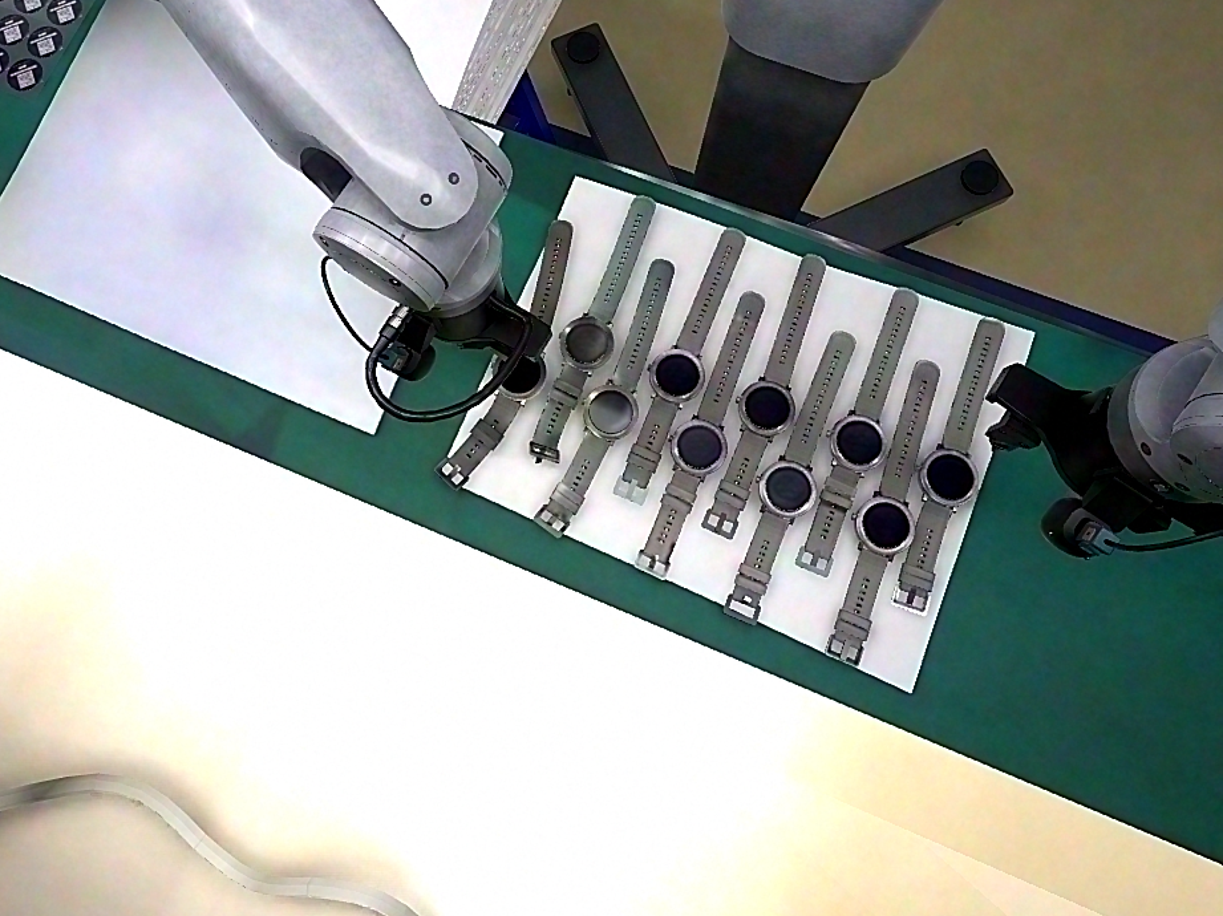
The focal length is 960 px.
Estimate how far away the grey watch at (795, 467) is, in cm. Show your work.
Actual size ~ 25.5 cm
Opposite edges: (725, 614), (856, 341)
Size in the image = sqrt((856 - 725)**2 + (614 - 341)**2) = 303 px
Depth = focal length * actual size / size in the image = 960 * 25.5 / 303 = 80.8 cm
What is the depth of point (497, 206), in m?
0.532
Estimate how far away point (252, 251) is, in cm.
87.1
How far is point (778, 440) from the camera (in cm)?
80.4
